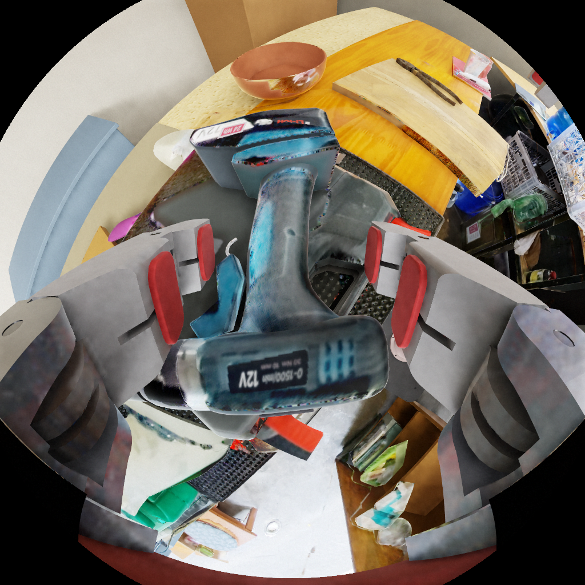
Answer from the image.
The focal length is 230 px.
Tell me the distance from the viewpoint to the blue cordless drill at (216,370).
Maybe 114 mm.

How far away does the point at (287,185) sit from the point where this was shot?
Maybe 141 mm.

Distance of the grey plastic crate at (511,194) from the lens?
I'd say 645 mm.

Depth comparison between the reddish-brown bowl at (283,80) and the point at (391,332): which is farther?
The point at (391,332) is the farther one.

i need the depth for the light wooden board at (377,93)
292 mm, roughly.

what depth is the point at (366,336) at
116 mm, roughly.

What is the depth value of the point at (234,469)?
It's roughly 276 mm from the lens.

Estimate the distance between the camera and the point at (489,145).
It's 270 mm away.

